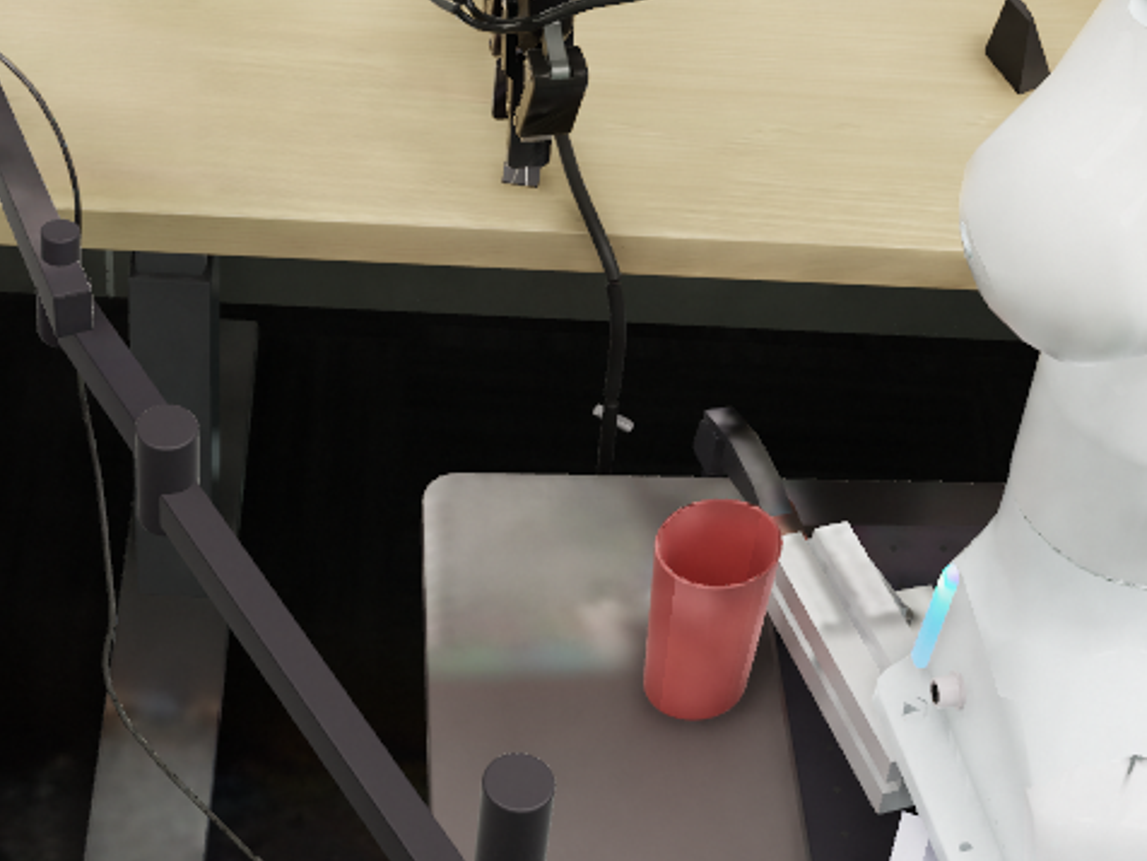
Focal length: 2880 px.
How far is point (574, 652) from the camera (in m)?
1.403
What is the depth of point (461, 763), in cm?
135.0
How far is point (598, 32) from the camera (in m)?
1.610
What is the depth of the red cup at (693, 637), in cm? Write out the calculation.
Actual size ≈ 11.0 cm
Edges: (673, 716), (731, 499)
Apparent size = √((731 − 673)² + (716 − 499)²) = 225 px
Depth = focal length × actual size / apparent size = 2880 × 11.0 / 225 = 140.8 cm
